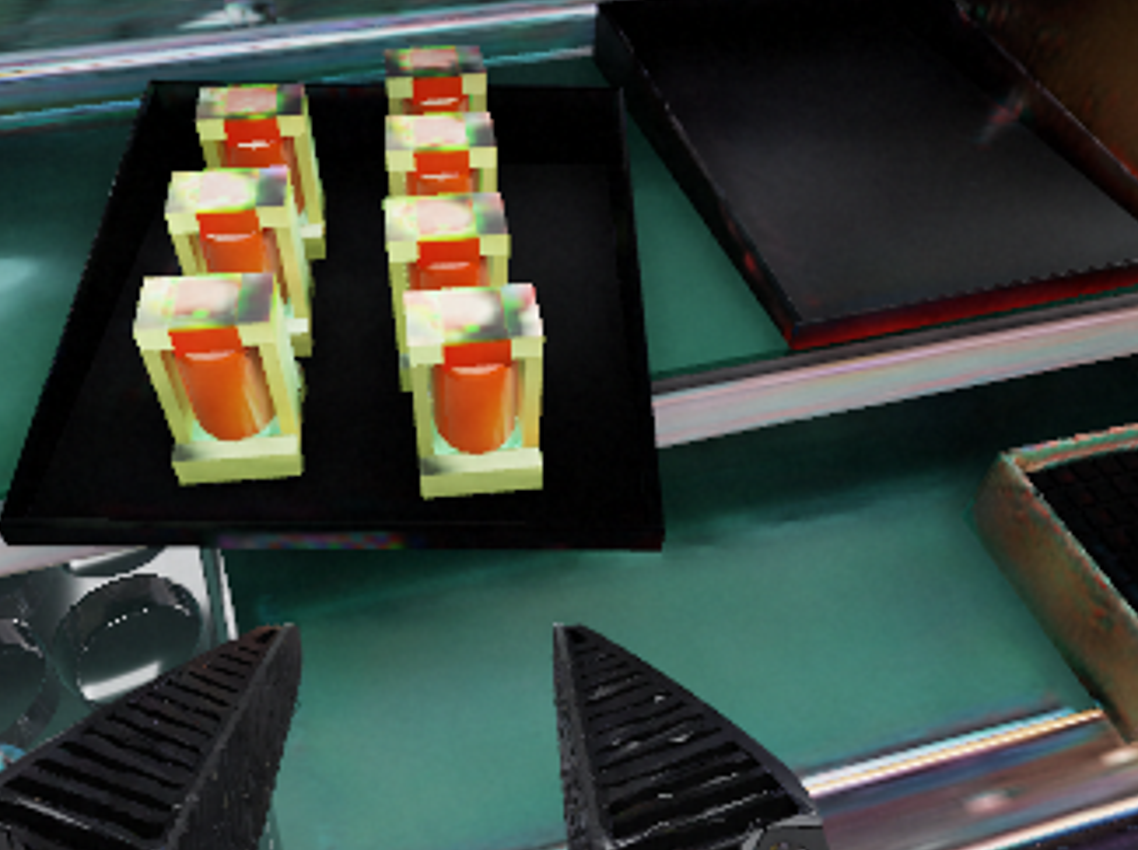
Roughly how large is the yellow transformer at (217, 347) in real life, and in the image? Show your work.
Actual size ≈ 5.3 cm
Edges: (213, 276), (226, 479)
Apparent size = √((226 − 213)² + (479 − 276)²) = 203 px
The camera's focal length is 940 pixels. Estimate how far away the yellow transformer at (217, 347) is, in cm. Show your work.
Depth = focal length × actual size ÷ apparent size = 940 × 5.3 ÷ 203 = 24.5 cm
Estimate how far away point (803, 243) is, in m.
0.331
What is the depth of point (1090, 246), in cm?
33.2
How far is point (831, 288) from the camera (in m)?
0.315
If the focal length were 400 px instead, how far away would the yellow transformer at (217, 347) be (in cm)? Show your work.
Depth = focal length × actual size ÷ apparent size = 400 × 5.3 ÷ 203 = 10.4 cm
